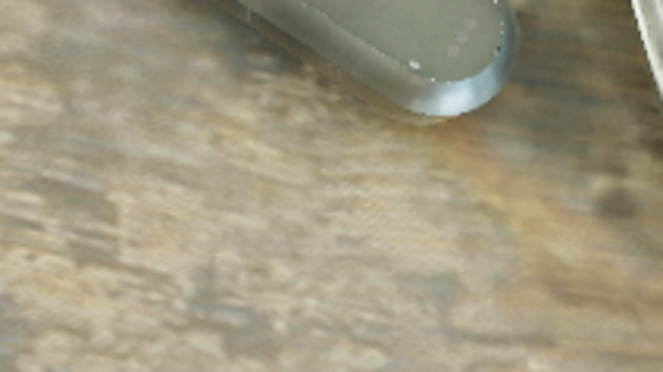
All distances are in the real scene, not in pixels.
Please give distance of the spot at pixel x=73, y=354 from the spot at pixel x=411, y=217. Reply in plain English. Answer: Roughly 3.3 in in a straight line.
Based on this photo, what's the distance between the spot at pixel x=652, y=154 and the spot at pixel x=373, y=195? Reply in plain English. Answer: My estimate is 2.7 in.
What's the depth to the spot at pixel x=551, y=42? Reply in plain English. Answer: Roughly 15.0 in.
From the camera, how far is the spot at pixel x=142, y=117? Reply in plain English. Answer: Depth: 14.1 in.
So how far away from us is the spot at pixel x=73, y=354 in this picture? Reply in plain English. Answer: Looks like 13.5 in.
In this image, is the spot at pixel x=320, y=79 over 10 in away from the camera? Answer: Yep
